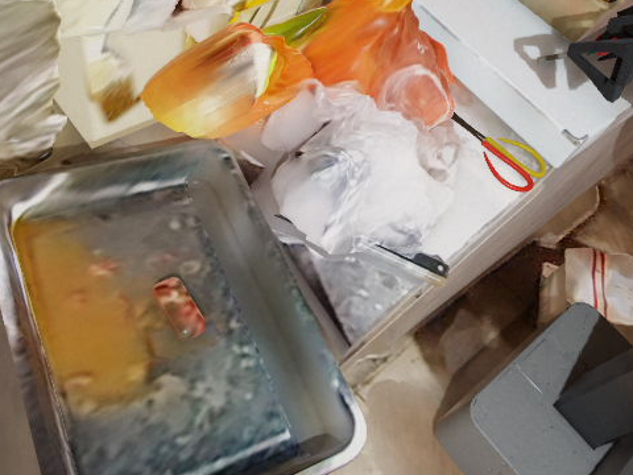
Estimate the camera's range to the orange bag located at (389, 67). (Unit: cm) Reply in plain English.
Looking through the camera, the orange bag located at (389, 67) is about 75.4 cm away.
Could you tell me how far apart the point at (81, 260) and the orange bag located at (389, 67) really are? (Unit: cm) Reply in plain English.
The point at (81, 260) and the orange bag located at (389, 67) are 44.8 cm apart.
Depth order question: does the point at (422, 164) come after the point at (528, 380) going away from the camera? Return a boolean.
False
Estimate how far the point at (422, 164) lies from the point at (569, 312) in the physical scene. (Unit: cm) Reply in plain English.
From the point at (569, 312) to the point at (422, 164) it is 90.0 cm.
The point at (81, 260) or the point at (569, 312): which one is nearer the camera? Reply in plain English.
Between the point at (81, 260) and the point at (569, 312), the one more in the foreground is the point at (81, 260).
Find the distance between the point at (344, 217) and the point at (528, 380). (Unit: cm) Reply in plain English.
The point at (528, 380) lies at a distance from the point at (344, 217) of about 86.5 cm.
